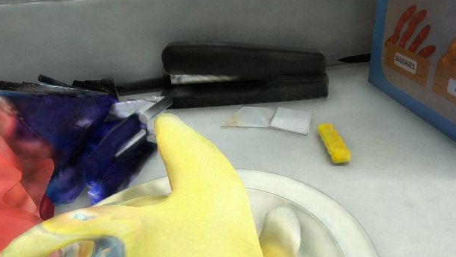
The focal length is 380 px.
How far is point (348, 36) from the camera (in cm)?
43.9
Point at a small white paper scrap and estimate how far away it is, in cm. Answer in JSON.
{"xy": [265, 118], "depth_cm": 33.3}
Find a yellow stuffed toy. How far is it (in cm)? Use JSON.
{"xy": [138, 254], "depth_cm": 10.8}
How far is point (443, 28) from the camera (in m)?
0.279
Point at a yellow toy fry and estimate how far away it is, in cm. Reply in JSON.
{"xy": [337, 152], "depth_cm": 26.0}
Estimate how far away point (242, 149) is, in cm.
28.7
